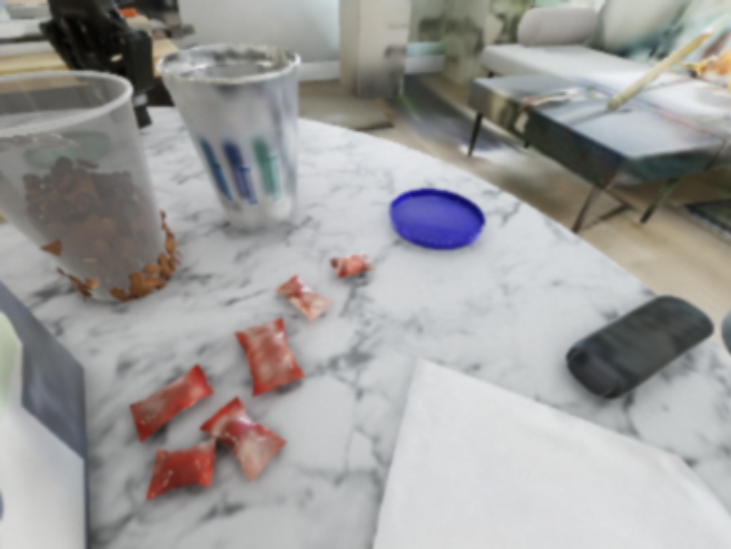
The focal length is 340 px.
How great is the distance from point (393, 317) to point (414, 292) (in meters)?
0.03

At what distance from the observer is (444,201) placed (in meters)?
0.34

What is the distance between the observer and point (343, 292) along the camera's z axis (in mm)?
250

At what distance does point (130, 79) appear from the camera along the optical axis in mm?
355

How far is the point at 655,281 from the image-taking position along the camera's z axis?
136.9cm

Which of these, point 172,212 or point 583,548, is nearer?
point 583,548

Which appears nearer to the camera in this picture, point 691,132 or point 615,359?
point 615,359

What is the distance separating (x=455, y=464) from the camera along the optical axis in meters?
0.17

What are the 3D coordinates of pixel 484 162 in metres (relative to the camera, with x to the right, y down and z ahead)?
(0.713, -0.672, 2.055)

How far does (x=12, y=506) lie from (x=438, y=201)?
33.3 centimetres

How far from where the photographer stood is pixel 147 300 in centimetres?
23.7

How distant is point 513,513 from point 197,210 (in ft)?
1.07

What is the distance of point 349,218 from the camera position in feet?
1.04

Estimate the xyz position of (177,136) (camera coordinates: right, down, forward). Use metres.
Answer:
(-0.243, -0.178, 0.432)

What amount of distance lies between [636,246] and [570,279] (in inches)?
64.24

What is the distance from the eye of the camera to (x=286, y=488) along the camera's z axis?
0.16m

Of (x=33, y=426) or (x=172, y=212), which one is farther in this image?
(x=172, y=212)

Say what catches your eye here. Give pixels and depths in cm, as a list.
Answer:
- black rounded slab (602, 355): 19.8 cm
- translucent grey cup (6, 140): 14.5 cm
- blue lid (421, 223): 31.0 cm
- wrapped sweet (181, 393): 18.1 cm
